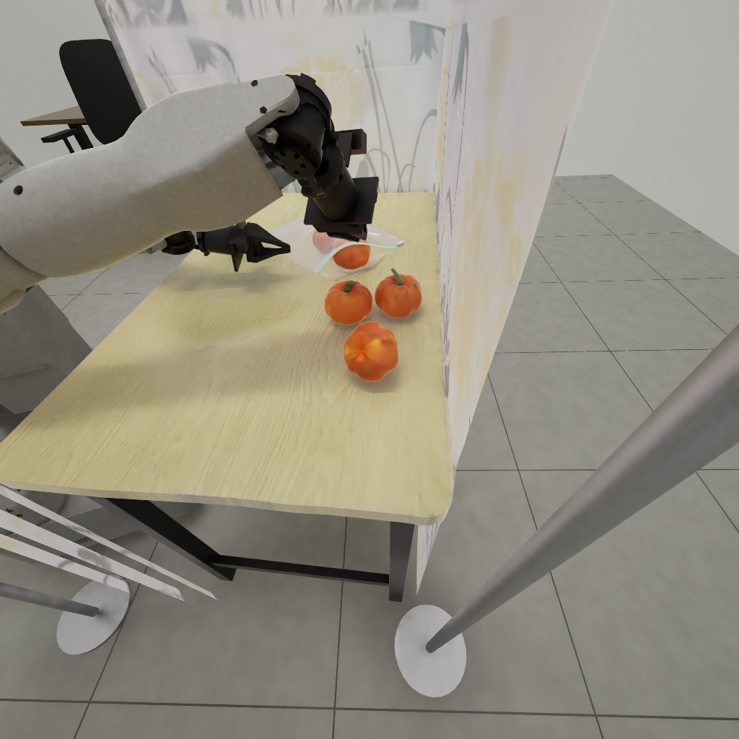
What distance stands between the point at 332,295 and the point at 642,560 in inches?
46.06

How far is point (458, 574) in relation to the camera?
3.135ft

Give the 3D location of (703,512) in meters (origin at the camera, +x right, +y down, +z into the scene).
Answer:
(1.059, 0.454, 1.044)

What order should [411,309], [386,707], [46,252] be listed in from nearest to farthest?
[46,252] < [411,309] < [386,707]

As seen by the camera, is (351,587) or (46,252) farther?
(351,587)

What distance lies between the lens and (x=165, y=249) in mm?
629

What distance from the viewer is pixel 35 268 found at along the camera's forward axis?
0.351 m

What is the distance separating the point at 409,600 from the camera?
0.916 meters

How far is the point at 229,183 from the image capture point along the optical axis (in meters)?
0.332

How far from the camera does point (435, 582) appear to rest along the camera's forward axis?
0.943m

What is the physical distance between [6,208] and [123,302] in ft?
6.791

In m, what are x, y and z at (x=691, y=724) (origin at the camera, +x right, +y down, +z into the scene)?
(0.721, 0.795, 0.738)

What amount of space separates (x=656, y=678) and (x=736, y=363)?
3.863 ft

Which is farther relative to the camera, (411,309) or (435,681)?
(435,681)

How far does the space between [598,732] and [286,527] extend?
898 millimetres

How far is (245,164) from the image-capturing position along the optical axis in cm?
32.2

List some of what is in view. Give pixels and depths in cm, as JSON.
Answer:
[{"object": "orange pumpkin", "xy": [372, 359], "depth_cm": 44.5}]

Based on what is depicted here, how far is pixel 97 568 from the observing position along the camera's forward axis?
39.54 inches
